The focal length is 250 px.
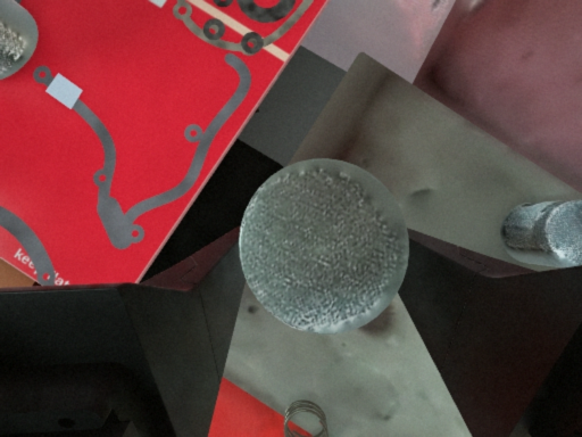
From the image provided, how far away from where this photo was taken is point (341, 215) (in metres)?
0.078

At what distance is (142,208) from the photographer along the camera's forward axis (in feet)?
0.569

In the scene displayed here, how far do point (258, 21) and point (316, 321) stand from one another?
20.1 centimetres

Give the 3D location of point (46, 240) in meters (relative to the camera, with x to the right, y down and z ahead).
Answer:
(-0.170, 0.015, 0.174)

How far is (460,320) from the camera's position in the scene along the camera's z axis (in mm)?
66

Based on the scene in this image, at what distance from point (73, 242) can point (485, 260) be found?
0.230 m

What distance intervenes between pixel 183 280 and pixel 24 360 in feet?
0.090

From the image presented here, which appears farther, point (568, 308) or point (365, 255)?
point (365, 255)

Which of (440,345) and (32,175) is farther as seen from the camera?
(32,175)

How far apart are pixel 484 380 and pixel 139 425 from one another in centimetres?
7.5

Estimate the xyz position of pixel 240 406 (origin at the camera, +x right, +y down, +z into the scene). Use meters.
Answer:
(-0.061, 0.228, 0.303)

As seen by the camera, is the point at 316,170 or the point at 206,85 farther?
the point at 206,85

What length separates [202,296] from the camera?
0.201 ft

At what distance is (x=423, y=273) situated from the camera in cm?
7.9

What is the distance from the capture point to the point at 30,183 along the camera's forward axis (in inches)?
6.89

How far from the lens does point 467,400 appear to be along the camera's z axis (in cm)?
6.6

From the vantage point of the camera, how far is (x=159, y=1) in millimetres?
179
